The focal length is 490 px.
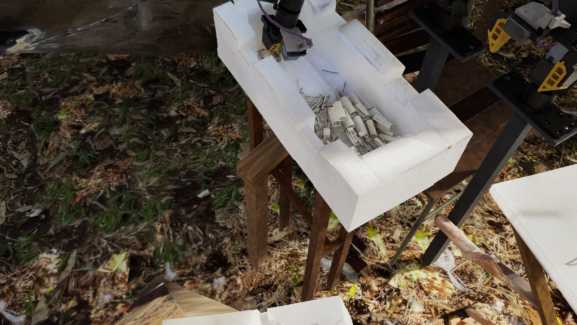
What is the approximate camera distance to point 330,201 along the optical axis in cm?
108.5

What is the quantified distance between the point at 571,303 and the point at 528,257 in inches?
11.86

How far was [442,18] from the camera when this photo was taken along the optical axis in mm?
1235

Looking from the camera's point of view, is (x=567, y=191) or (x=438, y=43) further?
(x=438, y=43)

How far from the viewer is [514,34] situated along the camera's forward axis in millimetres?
696

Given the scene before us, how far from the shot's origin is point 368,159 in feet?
3.254

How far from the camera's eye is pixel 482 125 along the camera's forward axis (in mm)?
1516

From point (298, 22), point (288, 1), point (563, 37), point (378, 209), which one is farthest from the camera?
point (298, 22)

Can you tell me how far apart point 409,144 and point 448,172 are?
0.640 feet

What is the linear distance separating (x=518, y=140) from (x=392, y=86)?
0.364m

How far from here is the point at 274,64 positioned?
44.60 inches

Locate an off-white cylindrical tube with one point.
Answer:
(360, 126)

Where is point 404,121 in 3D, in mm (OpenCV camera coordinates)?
(268, -96, 1136)

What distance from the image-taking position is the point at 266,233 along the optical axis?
71.82 inches

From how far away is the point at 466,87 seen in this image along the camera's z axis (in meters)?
1.609

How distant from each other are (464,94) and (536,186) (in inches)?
19.63

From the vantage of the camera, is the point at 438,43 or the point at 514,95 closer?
the point at 514,95

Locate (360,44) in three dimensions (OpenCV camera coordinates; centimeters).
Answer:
(17.4, -28.2, 117.9)
